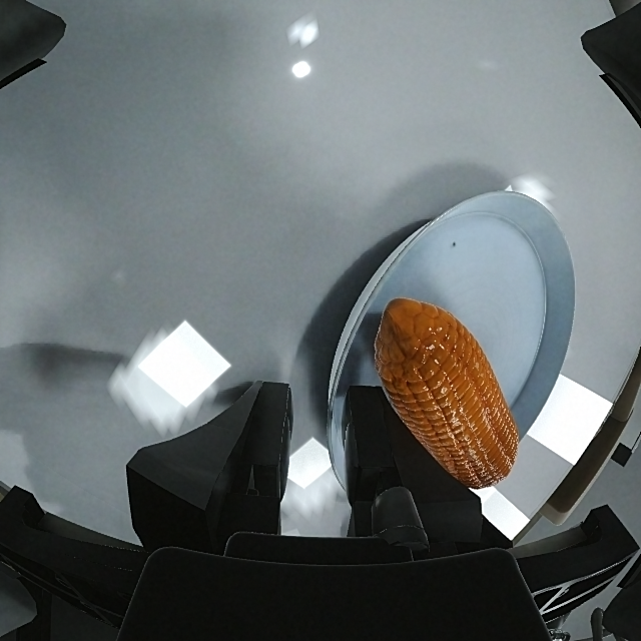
which farther the spot at (551, 351) or the orange corn located at (437, 350): The spot at (551, 351)
depth of the spot at (505, 432): 127 mm
true distance the orange corn located at (437, 350) to the spot at (513, 249): 94 mm
the spot at (513, 249) z distance from camera: 149 mm
distance from camera to the spot at (421, 369): 102 mm
the spot at (363, 339) or the spot at (458, 620) farther away: The spot at (363, 339)
the spot at (280, 618) camera distance: 18 mm
